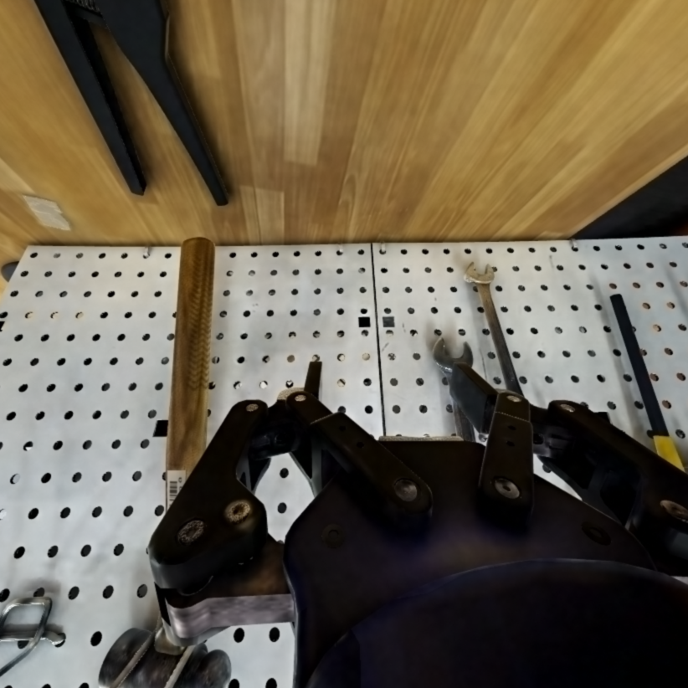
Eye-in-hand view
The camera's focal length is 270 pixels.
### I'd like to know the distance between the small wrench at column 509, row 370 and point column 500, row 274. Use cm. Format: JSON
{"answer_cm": 12.4}

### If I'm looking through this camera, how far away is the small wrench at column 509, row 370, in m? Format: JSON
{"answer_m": 0.240}

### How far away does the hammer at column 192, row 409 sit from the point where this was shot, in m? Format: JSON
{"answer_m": 0.198}

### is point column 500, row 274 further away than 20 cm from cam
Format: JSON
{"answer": true}

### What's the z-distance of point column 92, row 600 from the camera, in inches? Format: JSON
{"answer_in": 8.5}

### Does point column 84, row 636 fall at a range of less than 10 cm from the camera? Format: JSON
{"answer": false}

